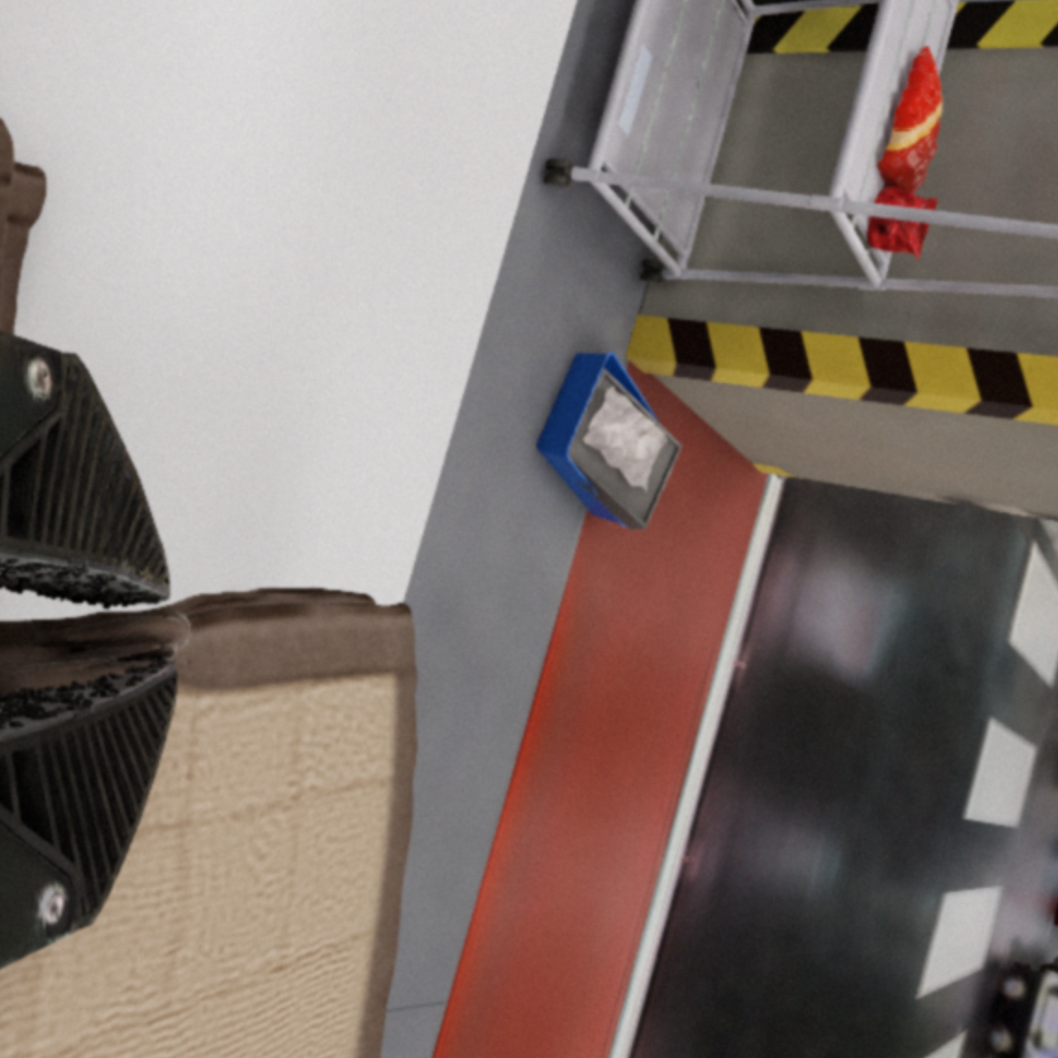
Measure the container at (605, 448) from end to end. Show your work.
Actual size: about 23.7 cm
Endpoints: (583, 504), (635, 384)
Size in pixels = sqrt((635 - 583)^2 + (504 - 384)^2) = 131 px
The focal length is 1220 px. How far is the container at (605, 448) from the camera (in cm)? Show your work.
Depth = focal length * actual size / size in pixels = 1220 * 23.7 / 131 = 220.7 cm
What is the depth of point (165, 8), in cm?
38.8
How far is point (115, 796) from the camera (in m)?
0.164
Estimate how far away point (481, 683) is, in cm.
209.6
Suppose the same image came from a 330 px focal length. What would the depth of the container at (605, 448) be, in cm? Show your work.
Depth = focal length * actual size / size in pixels = 330 * 23.7 / 131 = 59.7 cm
